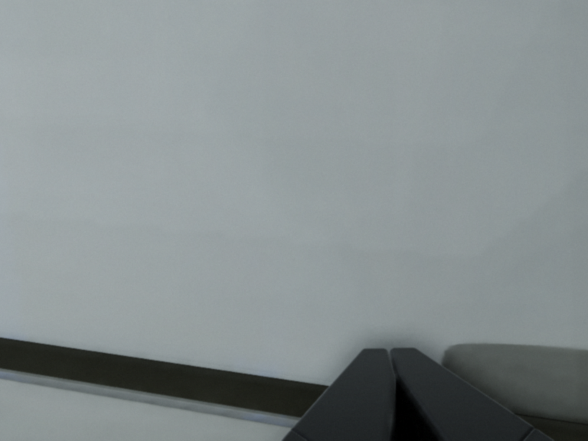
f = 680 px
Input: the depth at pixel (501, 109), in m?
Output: 0.098 m
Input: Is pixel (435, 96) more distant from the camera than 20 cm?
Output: no
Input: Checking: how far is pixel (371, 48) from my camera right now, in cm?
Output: 10.2 cm
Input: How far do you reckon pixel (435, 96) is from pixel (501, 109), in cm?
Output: 1.0 cm
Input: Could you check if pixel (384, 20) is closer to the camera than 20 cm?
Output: yes
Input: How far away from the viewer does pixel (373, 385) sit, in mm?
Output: 87 mm
